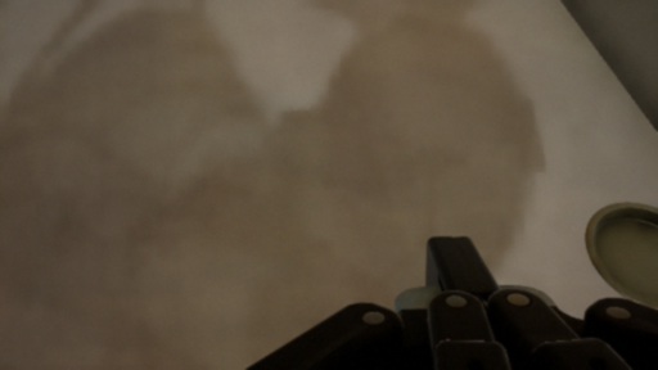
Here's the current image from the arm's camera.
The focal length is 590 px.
Question: Camera-to-spot at column 18, row 63 range, in cm?
Answer: 34 cm.

Question: camera to the spot at column 408, row 152 longer than camera to the spot at column 234, row 366? (Y/N)
Answer: Y.

Question: How far off is the spot at column 622, row 46 from whoever took this picture, in cm?
Answer: 38 cm.

Question: Find the distance between the spot at column 360, row 185 and the camera. (Unit: cm)
Answer: 30 cm.

Question: Tell me if the spot at column 298, row 63 is farther away than the spot at column 291, row 356. (Y/N)
Answer: Y.

